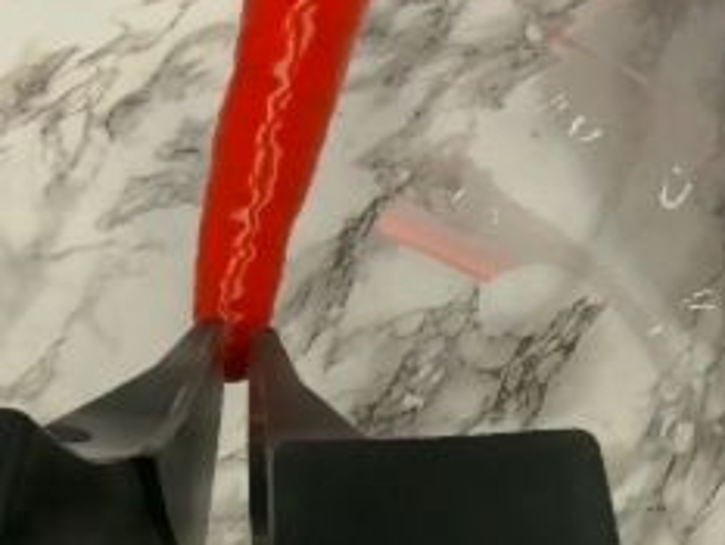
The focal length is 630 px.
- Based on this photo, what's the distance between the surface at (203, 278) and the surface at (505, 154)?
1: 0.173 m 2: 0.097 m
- 1
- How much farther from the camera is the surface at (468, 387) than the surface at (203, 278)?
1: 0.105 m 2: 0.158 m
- 1
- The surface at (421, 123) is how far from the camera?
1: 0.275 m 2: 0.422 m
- 1
